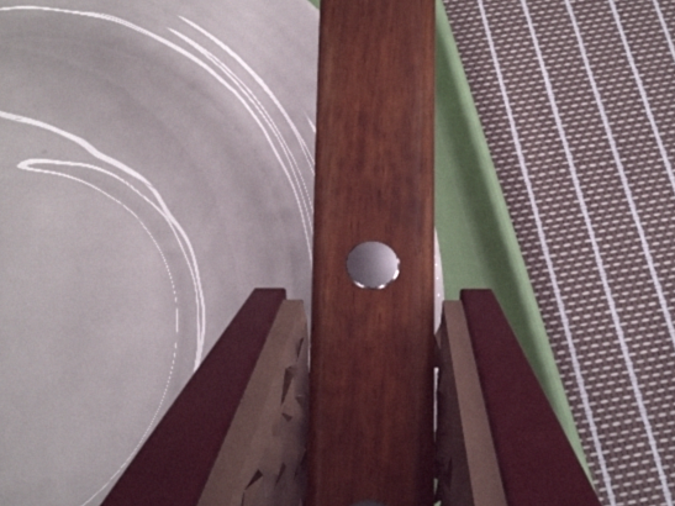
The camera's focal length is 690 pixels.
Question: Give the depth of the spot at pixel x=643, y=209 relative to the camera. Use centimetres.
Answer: 17.7

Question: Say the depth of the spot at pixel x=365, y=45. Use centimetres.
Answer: 8.8

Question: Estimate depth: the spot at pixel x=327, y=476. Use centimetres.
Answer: 7.0

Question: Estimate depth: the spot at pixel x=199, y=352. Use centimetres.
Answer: 16.5

